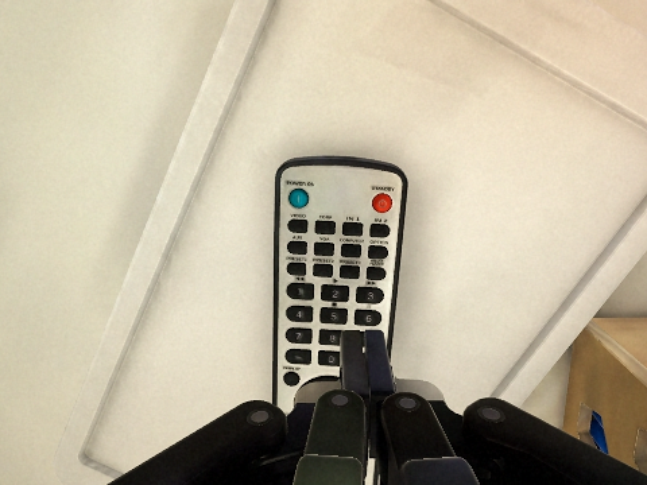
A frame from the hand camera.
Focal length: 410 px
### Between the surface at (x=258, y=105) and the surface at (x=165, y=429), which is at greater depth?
The surface at (x=165, y=429).

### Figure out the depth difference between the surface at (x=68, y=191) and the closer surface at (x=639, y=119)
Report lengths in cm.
About 16.4 centimeters.

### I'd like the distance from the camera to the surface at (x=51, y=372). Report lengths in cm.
About 36.9 centimeters.

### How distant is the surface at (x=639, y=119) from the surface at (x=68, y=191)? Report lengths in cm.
About 35.5 centimeters.

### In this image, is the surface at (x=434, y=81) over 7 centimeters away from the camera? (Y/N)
Y.

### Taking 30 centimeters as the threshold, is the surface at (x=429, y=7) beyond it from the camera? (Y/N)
N.

